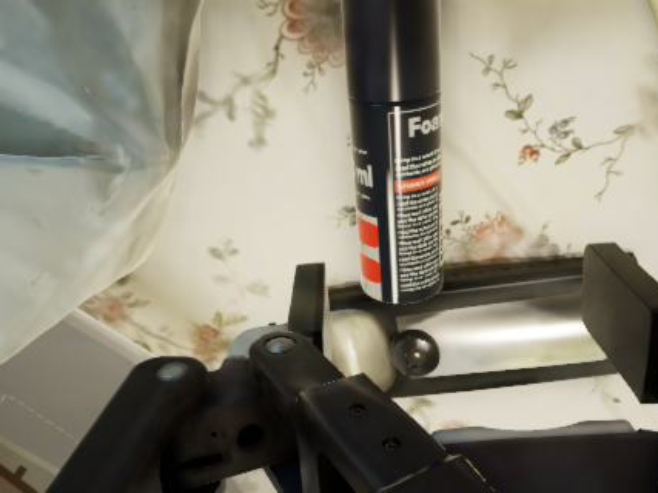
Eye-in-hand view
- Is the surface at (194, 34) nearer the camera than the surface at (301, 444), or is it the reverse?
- the surface at (301, 444)
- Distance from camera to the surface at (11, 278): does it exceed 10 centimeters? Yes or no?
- yes
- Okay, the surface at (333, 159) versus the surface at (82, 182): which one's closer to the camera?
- the surface at (82, 182)
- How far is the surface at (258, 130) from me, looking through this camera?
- 28.2 centimeters
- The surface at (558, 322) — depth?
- 28.5 centimeters
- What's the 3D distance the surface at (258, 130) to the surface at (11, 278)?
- 13.6 centimeters
